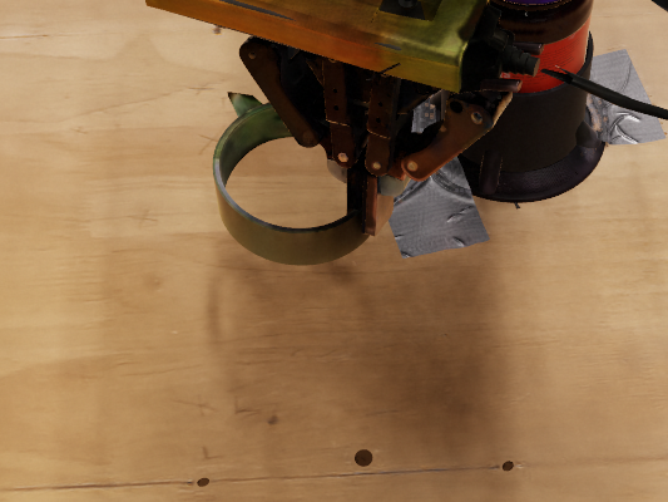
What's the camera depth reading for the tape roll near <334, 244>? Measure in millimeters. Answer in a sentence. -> It's about 848 millimeters away.
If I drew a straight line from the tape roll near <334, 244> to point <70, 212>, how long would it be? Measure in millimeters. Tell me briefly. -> ~182 millimeters
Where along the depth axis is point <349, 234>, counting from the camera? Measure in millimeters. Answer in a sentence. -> I'd say 851 millimeters.
